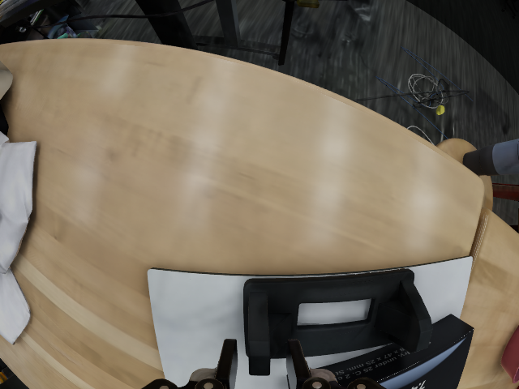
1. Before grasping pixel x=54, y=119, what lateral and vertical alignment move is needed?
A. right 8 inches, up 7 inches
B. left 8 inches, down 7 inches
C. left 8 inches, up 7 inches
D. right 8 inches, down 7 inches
C. left 8 inches, up 7 inches
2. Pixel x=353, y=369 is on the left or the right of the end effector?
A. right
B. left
A. right
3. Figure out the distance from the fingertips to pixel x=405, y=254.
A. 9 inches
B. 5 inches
B. 5 inches
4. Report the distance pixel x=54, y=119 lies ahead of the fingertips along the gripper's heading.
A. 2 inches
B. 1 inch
A. 2 inches
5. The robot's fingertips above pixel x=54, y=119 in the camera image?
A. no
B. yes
A. no
